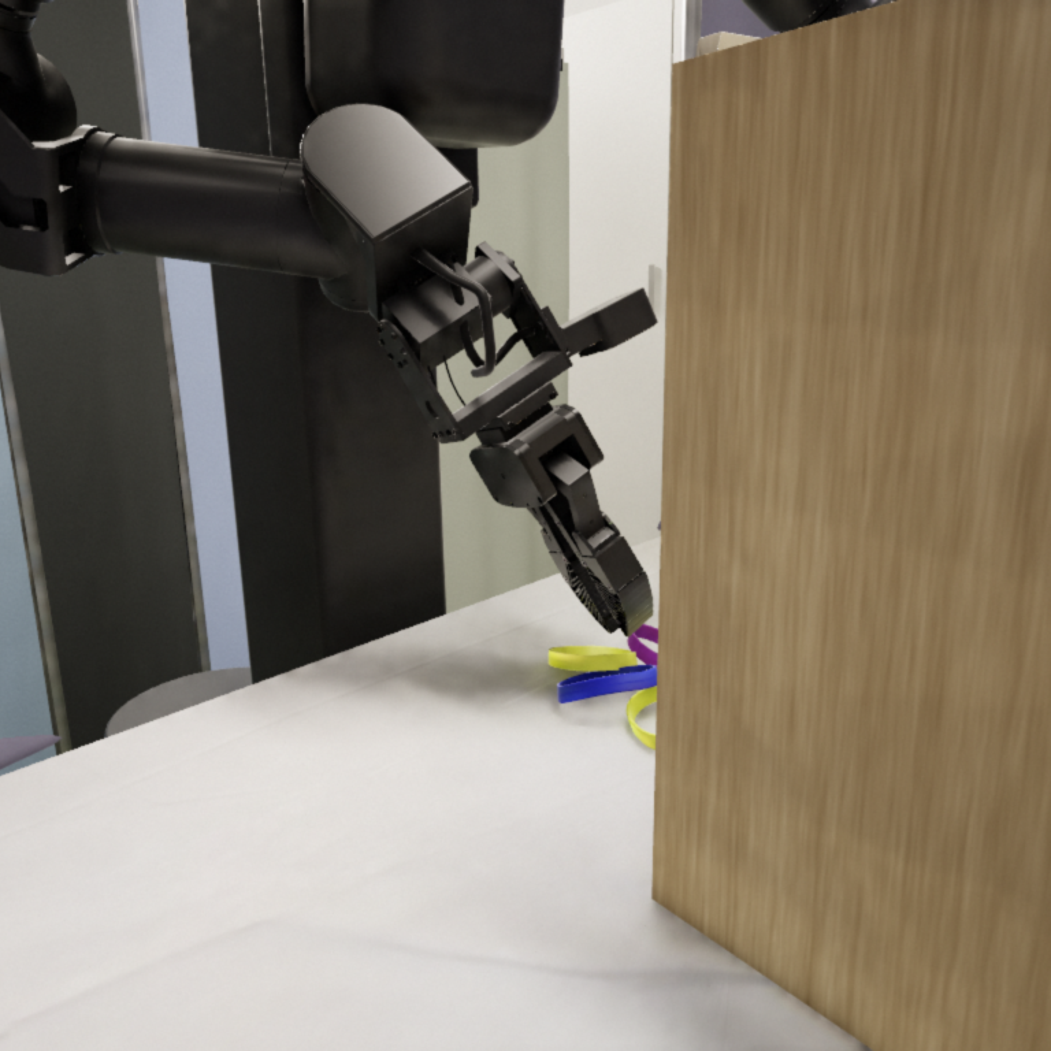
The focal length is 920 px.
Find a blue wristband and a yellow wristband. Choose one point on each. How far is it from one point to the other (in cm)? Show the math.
Blue wristband: pixel (579, 687), depth ~ 62.3 cm
Yellow wristband: pixel (571, 656), depth ~ 67.4 cm
Difference in the image plane ~ 1.4 cm
Depth difference = 67.4 - 62.3 = 5.1 cm
Distance = sqrt(difference in the image plane**2 + depth difference**2) = sqrt(1.4**2 + 5.1**2) = 5.3 cm
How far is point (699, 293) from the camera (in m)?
0.360
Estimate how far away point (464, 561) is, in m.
2.270
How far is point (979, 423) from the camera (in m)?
0.282
